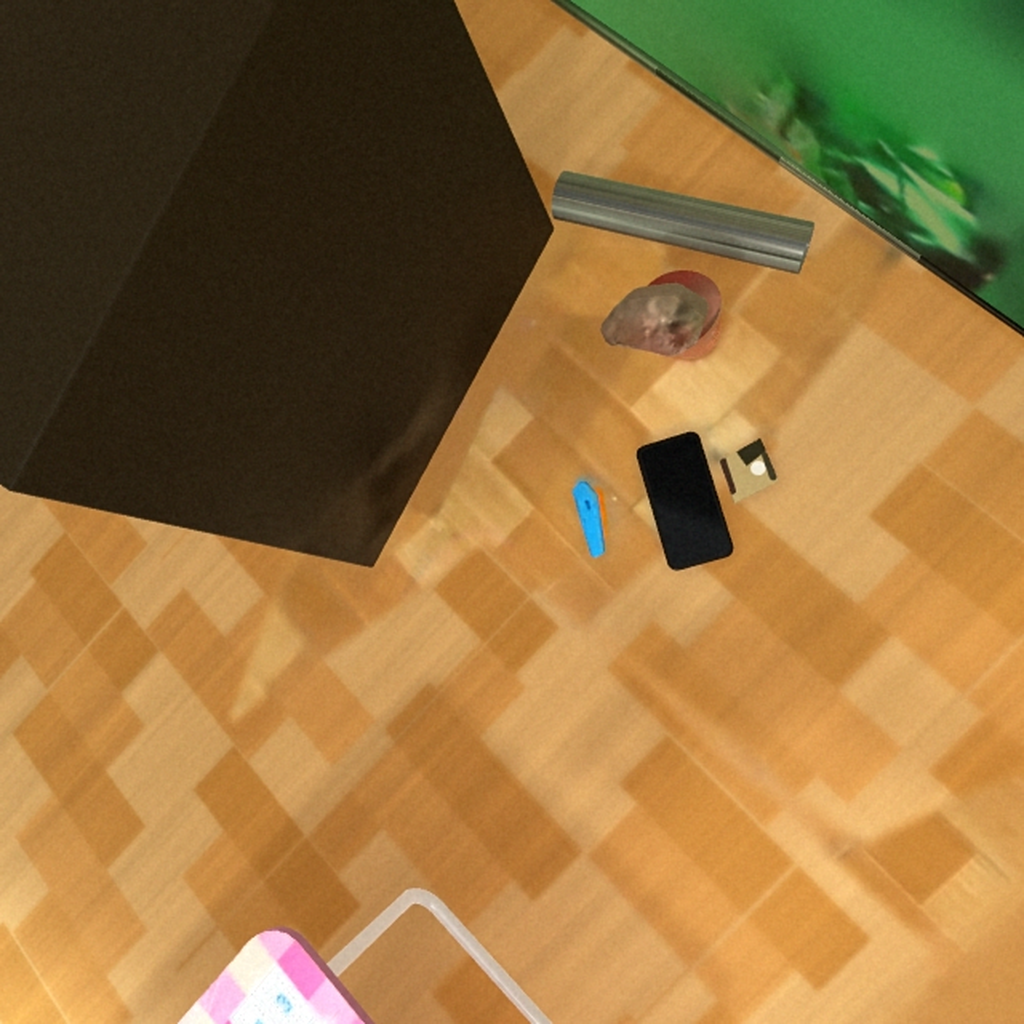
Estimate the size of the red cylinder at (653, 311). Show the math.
Physical size ≈ 11.3 cm
Edges: (612, 308), (721, 317)
Size in pixels = sqrt((721 - 612)^2 + (317 - 308)^2) = 109 px
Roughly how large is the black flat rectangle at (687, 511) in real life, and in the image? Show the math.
Physical size ≈ 15.3 cm
Edges: (665, 438), (703, 564)
Size in pixels = sqrt((703 - 665)^2 + (564 - 438)^2) = 132 px
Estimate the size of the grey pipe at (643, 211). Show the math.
Physical size ≈ 30.4 cm
Edges: (553, 192), (807, 248)
Size in pixels = sqrt((807 - 553)^2 + (248 - 192)^2) = 260 px
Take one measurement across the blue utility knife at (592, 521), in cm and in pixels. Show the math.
Physical size ≈ 8.9 cm
Edges: (581, 481), (602, 553)
Size in pixels = sqrt((602 - 581)^2 + (553 - 481)^2) = 75 px
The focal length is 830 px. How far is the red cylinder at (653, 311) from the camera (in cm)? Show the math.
Depth = focal length * physical size / size in pixels = 830 * 11.3 / 109 = 86.0 cm
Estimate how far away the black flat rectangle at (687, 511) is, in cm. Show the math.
Depth = focal length * physical size / size in pixels = 830 * 15.3 / 132 = 96.2 cm
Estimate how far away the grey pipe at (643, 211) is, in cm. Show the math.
Depth = focal length * physical size / size in pixels = 830 * 30.4 / 260 = 97.0 cm
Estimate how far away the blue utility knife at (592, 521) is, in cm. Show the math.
Depth = focal length * physical size / size in pixels = 830 * 8.9 / 75 = 98.5 cm
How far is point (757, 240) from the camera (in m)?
0.934
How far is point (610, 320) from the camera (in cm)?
82.6
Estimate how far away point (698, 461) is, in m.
0.957
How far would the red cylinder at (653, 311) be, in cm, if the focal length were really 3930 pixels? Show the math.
Depth = focal length * physical size / size in pixels = 3930 * 11.3 / 109 = 407.4 cm
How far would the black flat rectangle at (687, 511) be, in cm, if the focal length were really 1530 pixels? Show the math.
Depth = focal length * physical size / size in pixels = 1530 * 15.3 / 132 = 177.3 cm
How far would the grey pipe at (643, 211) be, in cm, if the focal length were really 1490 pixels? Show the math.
Depth = focal length * physical size / size in pixels = 1490 * 30.4 / 260 = 174.2 cm
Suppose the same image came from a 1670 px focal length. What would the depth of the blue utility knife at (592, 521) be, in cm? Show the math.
Depth = focal length * physical size / size in pixels = 1670 * 8.9 / 75 = 198.2 cm
